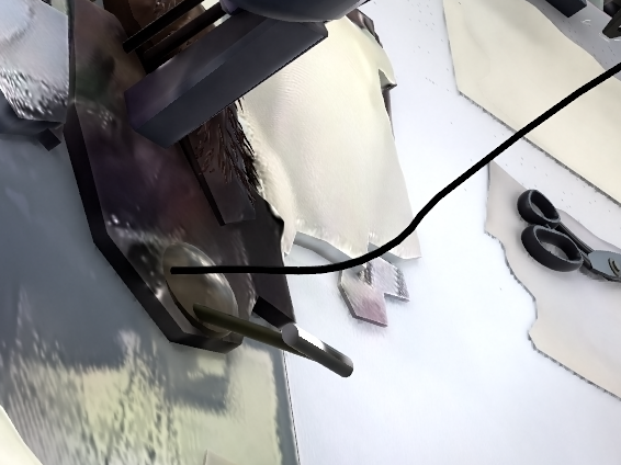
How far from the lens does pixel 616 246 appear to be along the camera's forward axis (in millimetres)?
3491

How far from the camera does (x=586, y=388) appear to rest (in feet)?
10.73

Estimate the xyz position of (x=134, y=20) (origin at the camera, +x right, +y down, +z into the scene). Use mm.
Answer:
(-150, -181, 2884)

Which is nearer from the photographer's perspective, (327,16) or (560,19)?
(327,16)

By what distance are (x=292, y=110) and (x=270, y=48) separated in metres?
0.26

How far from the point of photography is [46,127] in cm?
271.2

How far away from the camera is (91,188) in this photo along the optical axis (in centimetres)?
272.4

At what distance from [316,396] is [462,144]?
53.7 cm

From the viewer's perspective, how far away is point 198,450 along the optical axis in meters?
2.68

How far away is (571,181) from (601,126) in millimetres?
146

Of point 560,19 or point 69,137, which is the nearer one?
point 69,137

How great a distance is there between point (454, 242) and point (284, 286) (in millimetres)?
375

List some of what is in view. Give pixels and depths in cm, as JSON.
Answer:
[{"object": "long cream fabric strip", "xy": [607, 136], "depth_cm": 360.9}, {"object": "black bar", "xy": [568, 1], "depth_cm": 367.2}, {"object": "white fabric sheet", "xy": [609, 328], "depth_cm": 337.3}]

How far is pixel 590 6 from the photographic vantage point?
12.343 feet

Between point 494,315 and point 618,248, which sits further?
point 618,248

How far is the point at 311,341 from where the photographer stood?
261.7cm

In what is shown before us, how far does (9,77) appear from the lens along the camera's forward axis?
8.805 ft

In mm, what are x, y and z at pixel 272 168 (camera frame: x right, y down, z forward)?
(-33, -56, 2938)
